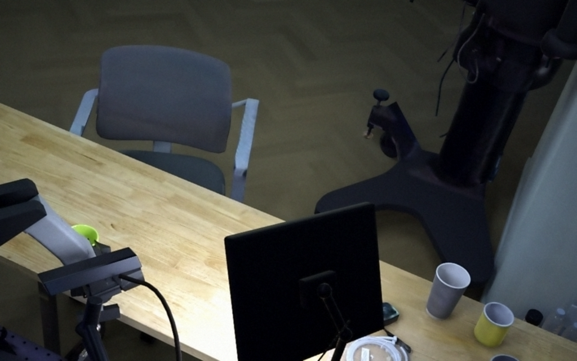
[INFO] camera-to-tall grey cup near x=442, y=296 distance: 6 feet
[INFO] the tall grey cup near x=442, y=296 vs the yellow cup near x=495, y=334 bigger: The tall grey cup
